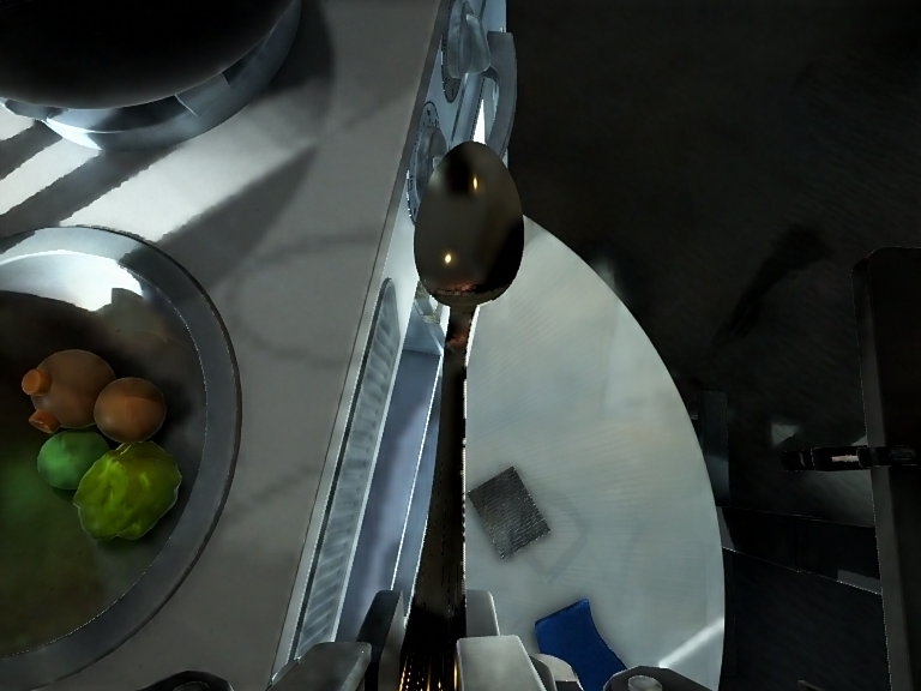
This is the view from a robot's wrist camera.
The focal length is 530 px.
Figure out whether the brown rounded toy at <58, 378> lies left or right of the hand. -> left
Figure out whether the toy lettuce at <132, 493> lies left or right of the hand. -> left
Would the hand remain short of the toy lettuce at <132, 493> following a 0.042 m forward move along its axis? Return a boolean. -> True
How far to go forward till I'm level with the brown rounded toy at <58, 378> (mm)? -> 93
